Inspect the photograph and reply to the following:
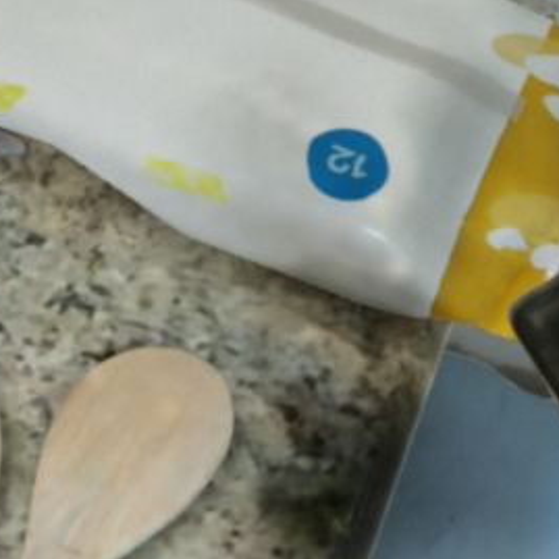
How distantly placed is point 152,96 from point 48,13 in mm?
51

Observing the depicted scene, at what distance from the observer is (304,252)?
0.897m

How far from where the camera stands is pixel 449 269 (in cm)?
88.9

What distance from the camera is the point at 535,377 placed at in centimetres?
142.2

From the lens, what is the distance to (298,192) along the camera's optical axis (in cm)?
88.4

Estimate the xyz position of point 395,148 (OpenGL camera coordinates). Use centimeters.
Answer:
(4.2, 4.7, -89.5)

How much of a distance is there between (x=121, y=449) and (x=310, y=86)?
15.1 centimetres

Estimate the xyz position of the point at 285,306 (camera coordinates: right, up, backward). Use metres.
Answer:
(0.002, -0.010, -0.920)

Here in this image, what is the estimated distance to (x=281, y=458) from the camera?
886mm

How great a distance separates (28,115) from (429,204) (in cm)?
14.8

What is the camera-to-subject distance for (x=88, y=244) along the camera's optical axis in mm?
926

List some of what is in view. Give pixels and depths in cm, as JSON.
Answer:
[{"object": "white plastic packet", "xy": [497, 131], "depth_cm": 91.4}, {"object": "wooden spoon", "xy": [150, 468], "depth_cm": 86.6}]

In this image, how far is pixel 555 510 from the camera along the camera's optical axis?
1174 mm

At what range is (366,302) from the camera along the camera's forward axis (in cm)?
91.0
